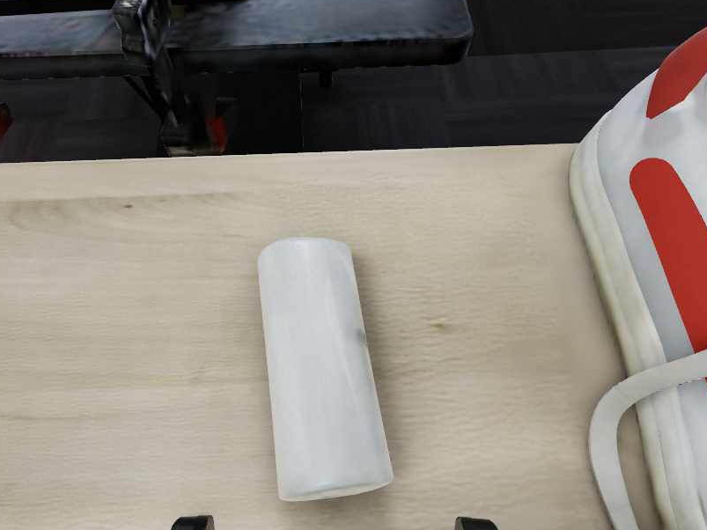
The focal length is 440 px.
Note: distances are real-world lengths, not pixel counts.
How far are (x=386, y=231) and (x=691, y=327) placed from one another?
0.105 metres

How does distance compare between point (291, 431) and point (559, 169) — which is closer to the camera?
point (291, 431)

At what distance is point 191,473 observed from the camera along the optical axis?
0.481 feet

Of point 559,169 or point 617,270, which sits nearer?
point 617,270

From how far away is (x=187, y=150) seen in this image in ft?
0.998

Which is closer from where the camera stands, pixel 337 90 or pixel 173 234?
pixel 173 234

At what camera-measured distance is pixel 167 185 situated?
0.195m

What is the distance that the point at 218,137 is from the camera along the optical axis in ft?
1.187

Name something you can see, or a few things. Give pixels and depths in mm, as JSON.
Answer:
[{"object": "shoelace", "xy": [606, 480], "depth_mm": 151}, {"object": "clamp", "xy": [188, 104], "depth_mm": 304}]

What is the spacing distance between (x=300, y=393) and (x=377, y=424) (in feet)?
0.079

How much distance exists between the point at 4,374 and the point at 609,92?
1.714 metres

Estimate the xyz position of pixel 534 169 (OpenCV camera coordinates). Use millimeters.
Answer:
(83, -45, 209)

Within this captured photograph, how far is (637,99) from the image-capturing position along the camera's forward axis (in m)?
0.167

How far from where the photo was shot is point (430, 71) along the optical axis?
146.1 cm

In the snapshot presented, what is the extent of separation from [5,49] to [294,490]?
320 mm

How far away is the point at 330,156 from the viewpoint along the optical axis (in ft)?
0.679

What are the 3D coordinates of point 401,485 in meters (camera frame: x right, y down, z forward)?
(0.015, 0.072, 0.150)

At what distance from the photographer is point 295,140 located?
41.40 inches
